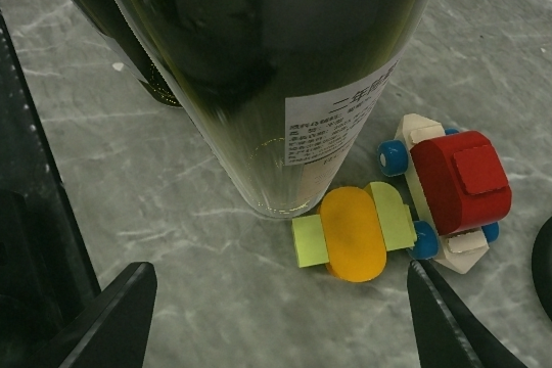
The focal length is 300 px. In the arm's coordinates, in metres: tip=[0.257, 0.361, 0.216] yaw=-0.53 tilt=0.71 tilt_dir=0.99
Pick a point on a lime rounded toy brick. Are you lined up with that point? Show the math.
Lime rounded toy brick: at (397, 218)
Going straight down, the gripper lands at: (285, 276)
Error right in the picture ≈ 0.076 m
Error up in the picture ≈ 0.039 m
Picture right, in the arm's axes = (cos(yaw), sin(yaw)) = (cos(-0.53), sin(-0.53)) = (0.863, -0.506)
Picture up, in the arm's axes = (-sin(yaw), cos(yaw)) = (0.506, 0.863)
Move = error right · picture right + error up · picture up = 0.076 · (0.863, -0.506) + 0.039 · (0.506, 0.863) = (0.085, -0.005) m
Goal = tip + move = (0.257, 0.361) + (0.085, -0.005) = (0.342, 0.356) m
Distance to move = √(0.085² + (-0.005)²) = 0.085 m
Lined up (within 0.02 m)? 0.085 ≥ 0.02, so no
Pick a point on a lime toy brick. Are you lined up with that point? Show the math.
Lime toy brick: at (311, 225)
Going straight down, the gripper lands at: (285, 276)
Error right in the picture ≈ 0.017 m
Error up in the picture ≈ 0.033 m
Picture right, in the arm's axes = (cos(yaw), sin(yaw)) = (cos(-0.53), sin(-0.53)) = (0.863, -0.506)
Picture up, in the arm's axes = (-sin(yaw), cos(yaw)) = (0.506, 0.863)
Move = error right · picture right + error up · picture up = 0.017 · (0.863, -0.506) + 0.033 · (0.506, 0.863) = (0.031, 0.020) m
Goal = tip + move = (0.257, 0.361) + (0.031, 0.020) = (0.288, 0.381) m
Distance to move = √(0.031² + 0.020²) = 0.037 m
Lined up (within 0.02 m)? 0.037 ≥ 0.02, so no
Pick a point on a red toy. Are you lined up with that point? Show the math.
Red toy: at (468, 182)
Going straight down, the gripper lands at: (285, 276)
Error right in the picture ≈ 0.104 m
Error up in the picture ≈ 0.054 m
Picture right, in the arm's axes = (cos(yaw), sin(yaw)) = (cos(-0.53), sin(-0.53)) = (0.863, -0.506)
Picture up, in the arm's axes = (-sin(yaw), cos(yaw)) = (0.506, 0.863)
Move = error right · picture right + error up · picture up = 0.104 · (0.863, -0.506) + 0.054 · (0.506, 0.863) = (0.117, -0.006) m
Goal = tip + move = (0.257, 0.361) + (0.117, -0.006) = (0.374, 0.355) m
Distance to move = √(0.117² + (-0.006)²) = 0.117 m
Lined up (within 0.02 m)? 0.117 ≥ 0.02, so no
